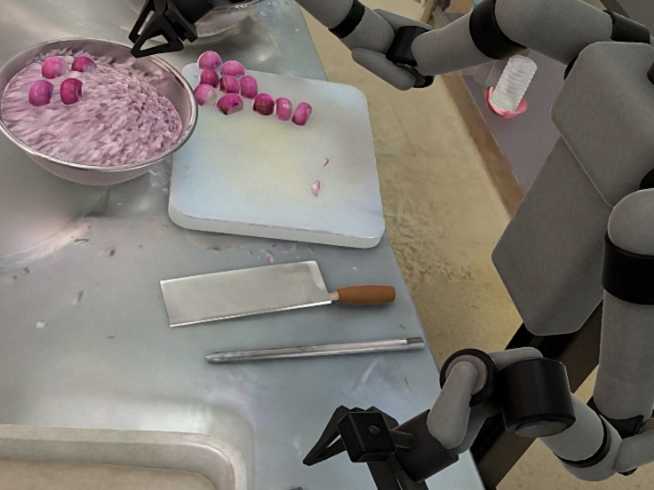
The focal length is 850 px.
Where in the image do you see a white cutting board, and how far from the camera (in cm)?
[267,176], 139.7 cm

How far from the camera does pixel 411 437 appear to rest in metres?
0.81

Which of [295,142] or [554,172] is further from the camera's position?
[295,142]

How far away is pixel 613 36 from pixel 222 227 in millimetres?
618

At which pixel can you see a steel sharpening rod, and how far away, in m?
(305, 349), 1.198 m

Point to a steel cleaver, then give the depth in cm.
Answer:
[243,296], 123.8 cm

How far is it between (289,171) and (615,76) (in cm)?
56.3

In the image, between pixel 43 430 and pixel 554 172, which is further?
pixel 554 172

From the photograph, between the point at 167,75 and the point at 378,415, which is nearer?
the point at 378,415

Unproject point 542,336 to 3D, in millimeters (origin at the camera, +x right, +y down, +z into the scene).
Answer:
(360, 154, 1439)

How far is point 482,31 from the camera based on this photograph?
45.37 inches

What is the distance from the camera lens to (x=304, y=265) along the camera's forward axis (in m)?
1.30

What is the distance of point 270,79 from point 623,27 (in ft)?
2.17

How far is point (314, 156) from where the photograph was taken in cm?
145.8

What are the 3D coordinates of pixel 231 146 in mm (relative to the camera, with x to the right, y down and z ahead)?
(-161, -166, 1424)

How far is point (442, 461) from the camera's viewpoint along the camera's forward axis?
32.06 inches

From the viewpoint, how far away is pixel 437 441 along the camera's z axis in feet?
2.65

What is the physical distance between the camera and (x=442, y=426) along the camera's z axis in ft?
2.65

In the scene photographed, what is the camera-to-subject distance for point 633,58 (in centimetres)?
106.3

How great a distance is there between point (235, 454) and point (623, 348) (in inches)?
17.68
